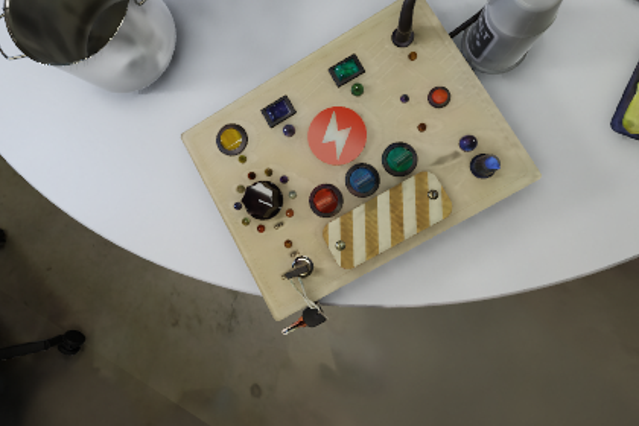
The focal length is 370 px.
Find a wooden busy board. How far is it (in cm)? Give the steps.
Pixel: (420, 128)
Edges: (233, 239), (482, 85)
Apparent size = √((482 − 233)² + (239 − 85)²) = 293 px
True size ≈ 19.4 cm
Distance from the camera = focal length × true size / apparent size = 370 × 19.4 / 293 = 24.5 cm
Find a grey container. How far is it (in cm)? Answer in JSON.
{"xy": [510, 22], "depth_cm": 21.0}
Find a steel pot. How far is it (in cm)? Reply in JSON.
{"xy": [89, 35], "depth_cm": 31.8}
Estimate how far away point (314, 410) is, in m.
0.976
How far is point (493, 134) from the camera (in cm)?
23.5
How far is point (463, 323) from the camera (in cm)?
93.8
